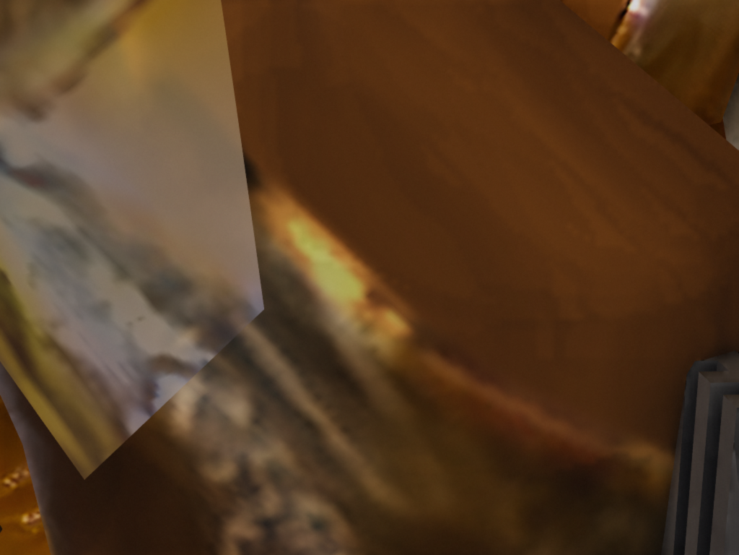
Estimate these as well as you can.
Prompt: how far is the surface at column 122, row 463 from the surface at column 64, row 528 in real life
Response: 1.3 cm

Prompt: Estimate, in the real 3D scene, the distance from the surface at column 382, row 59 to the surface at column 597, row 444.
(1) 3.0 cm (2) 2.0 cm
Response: 1

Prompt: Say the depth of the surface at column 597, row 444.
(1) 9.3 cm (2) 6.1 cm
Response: 2

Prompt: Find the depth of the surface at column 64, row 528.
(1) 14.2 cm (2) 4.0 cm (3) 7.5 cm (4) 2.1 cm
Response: 3

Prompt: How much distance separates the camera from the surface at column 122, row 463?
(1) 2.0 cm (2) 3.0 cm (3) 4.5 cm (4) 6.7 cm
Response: 4

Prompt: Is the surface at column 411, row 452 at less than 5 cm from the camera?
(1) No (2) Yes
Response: 1

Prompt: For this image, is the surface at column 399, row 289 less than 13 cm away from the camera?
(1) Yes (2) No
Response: 1

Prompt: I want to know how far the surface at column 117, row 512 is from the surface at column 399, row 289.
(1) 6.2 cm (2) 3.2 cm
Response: 2

